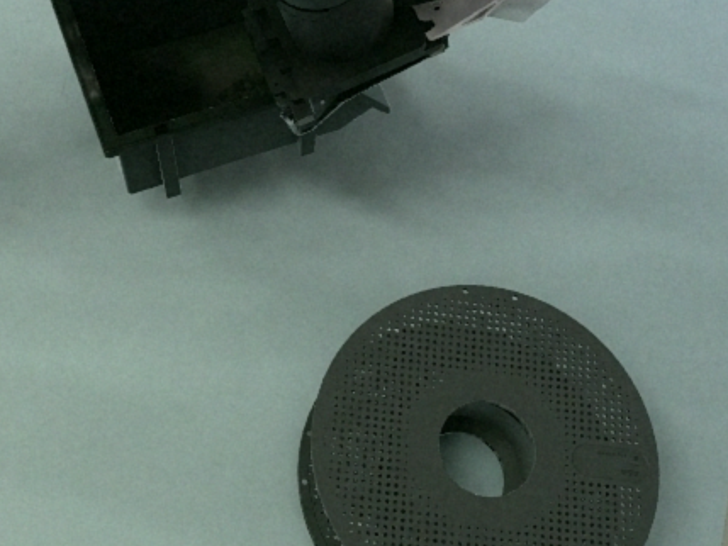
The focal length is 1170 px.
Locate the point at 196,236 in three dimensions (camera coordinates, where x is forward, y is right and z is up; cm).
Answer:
(76.6, -11.1, 2.4)

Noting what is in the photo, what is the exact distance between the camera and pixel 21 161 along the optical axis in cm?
76.7

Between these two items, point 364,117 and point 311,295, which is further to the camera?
point 364,117

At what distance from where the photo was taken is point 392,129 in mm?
824

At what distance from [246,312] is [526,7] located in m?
0.263

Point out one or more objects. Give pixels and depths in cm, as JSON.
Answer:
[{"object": "dark grey spool", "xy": [559, 446], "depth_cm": 67.7}]

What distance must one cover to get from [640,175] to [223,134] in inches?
12.38

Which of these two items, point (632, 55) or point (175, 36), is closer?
point (175, 36)

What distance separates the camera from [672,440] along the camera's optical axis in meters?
0.763

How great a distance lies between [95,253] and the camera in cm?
74.9

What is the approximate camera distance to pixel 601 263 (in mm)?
807

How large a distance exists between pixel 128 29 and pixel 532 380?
1.101 ft

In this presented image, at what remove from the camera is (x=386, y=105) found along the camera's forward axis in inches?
28.76

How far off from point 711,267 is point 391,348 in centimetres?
26.7

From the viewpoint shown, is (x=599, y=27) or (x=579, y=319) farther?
(x=599, y=27)

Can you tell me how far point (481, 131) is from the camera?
32.89 inches

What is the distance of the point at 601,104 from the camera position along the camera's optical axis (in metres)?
0.862

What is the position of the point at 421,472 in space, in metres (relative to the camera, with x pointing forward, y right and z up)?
(0.657, 0.032, -0.111)
